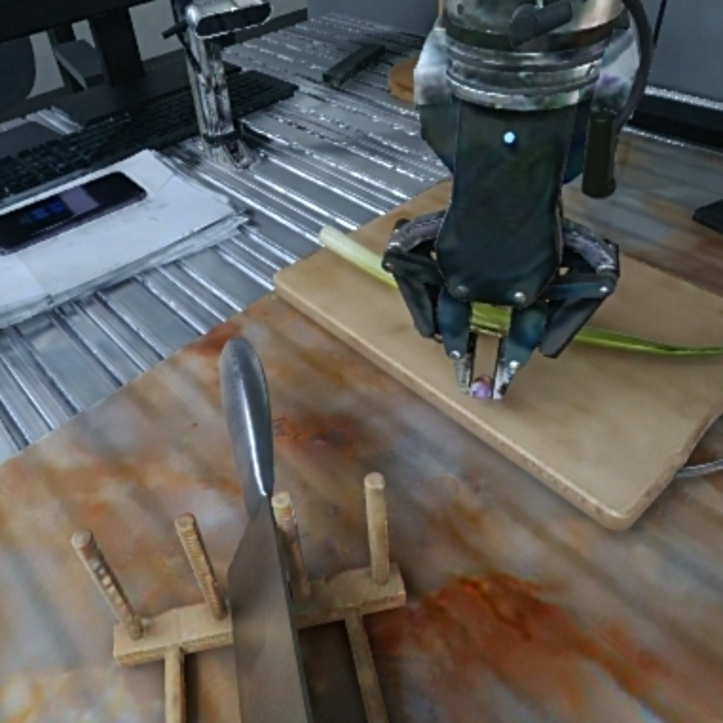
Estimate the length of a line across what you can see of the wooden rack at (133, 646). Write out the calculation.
Real size ≈ 6.2 cm
Edge pixels: (118, 664), (231, 622)
Size in the image = √((231 - 118)² + (664 - 622)²) = 121 px
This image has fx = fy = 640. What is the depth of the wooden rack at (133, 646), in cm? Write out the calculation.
Distance = focal length × real size / size in the image = 640 × 6.2 / 121 = 32.8 cm
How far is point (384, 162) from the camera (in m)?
0.754
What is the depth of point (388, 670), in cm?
32.5
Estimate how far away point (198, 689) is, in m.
0.326
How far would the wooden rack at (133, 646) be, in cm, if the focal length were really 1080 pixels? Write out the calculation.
Distance = focal length × real size / size in the image = 1080 × 6.2 / 121 = 55.3 cm
